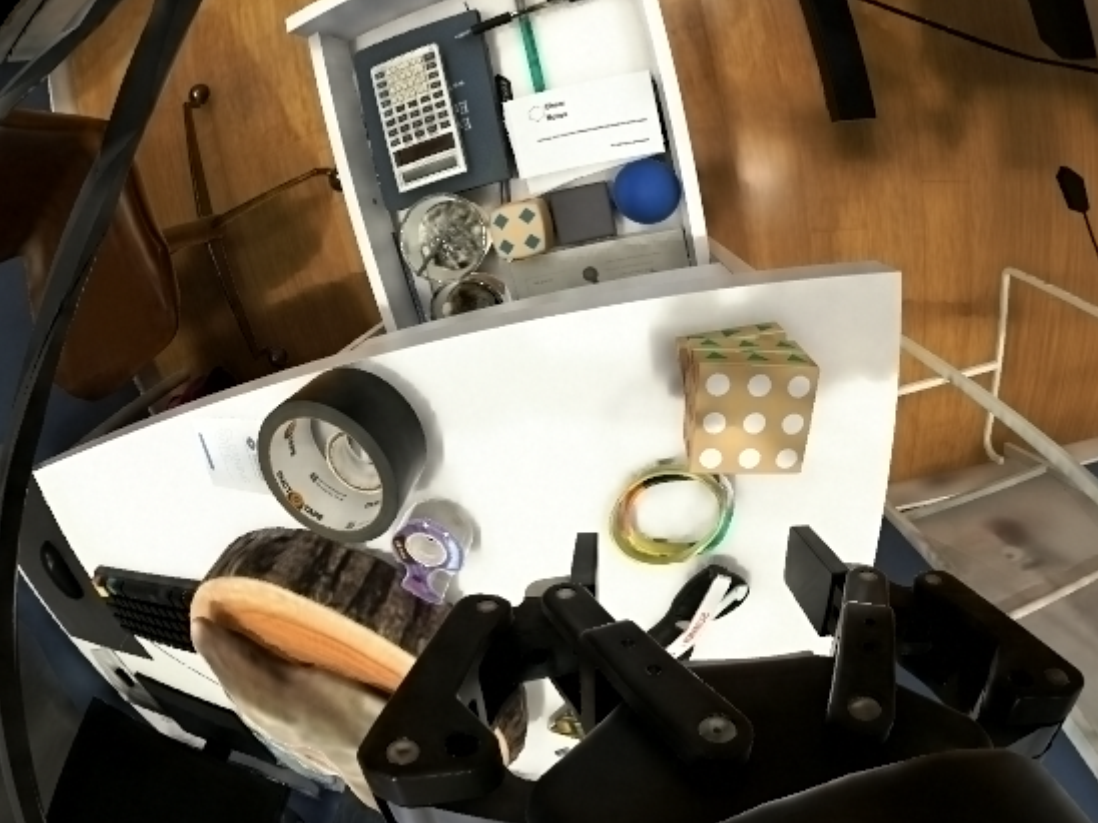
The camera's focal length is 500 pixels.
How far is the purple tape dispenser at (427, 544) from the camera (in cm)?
32.9
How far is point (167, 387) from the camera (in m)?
1.02
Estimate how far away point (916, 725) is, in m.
0.07
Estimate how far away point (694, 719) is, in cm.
6.9
